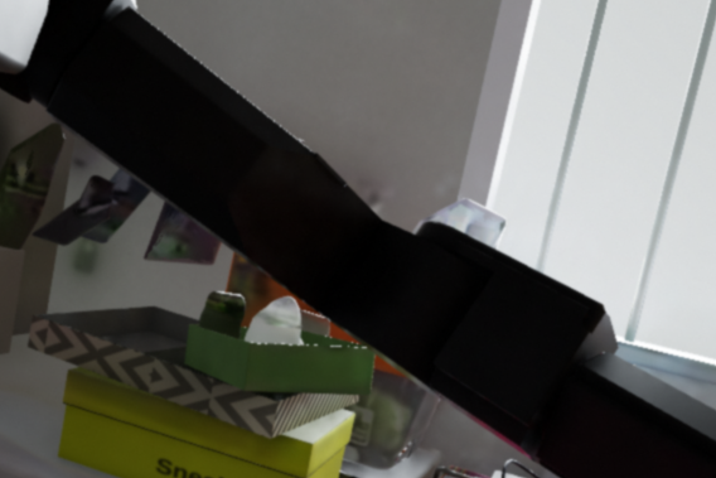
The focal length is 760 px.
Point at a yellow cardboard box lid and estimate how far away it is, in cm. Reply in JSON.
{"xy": [291, 453], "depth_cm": 76.3}
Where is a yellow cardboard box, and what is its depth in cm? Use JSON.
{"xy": [155, 468], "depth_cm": 81.0}
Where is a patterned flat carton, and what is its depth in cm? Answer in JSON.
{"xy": [82, 334], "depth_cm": 84.5}
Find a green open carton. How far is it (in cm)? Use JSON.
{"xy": [306, 376], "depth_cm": 74.7}
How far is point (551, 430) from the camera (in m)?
0.48
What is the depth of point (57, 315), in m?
0.91
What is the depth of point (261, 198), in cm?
50.1
